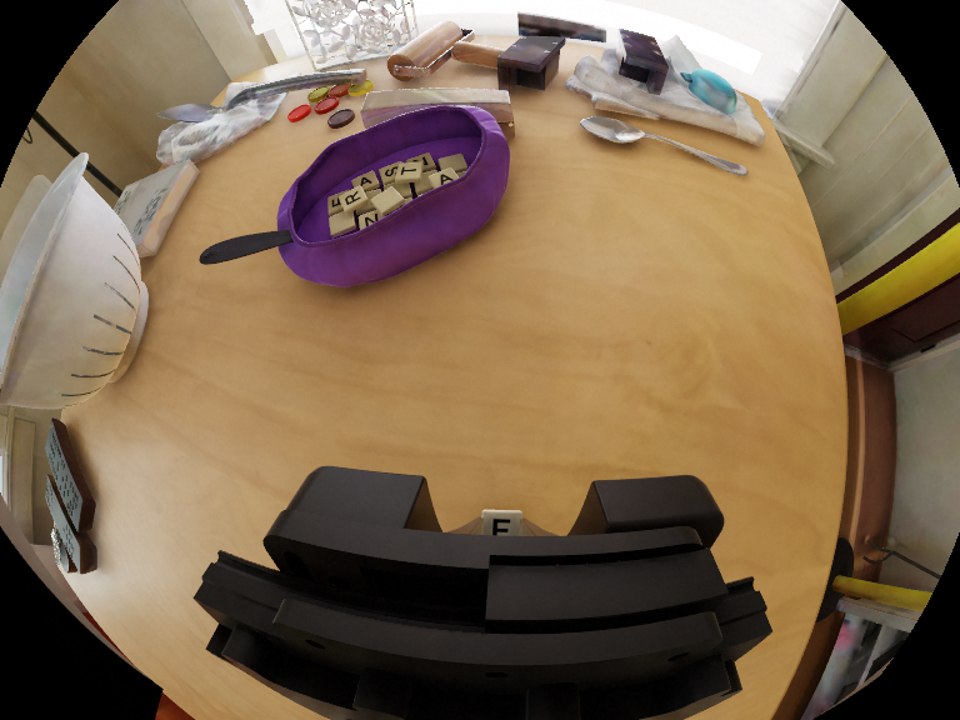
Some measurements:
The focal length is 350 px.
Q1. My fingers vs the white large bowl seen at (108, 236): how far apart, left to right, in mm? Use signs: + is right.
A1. -333

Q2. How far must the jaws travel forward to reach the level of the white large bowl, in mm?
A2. 63

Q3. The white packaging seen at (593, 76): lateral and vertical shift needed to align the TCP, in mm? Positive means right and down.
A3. (88, -288)

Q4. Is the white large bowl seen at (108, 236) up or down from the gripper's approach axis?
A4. up

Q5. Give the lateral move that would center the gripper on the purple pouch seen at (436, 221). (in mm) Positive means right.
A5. -46

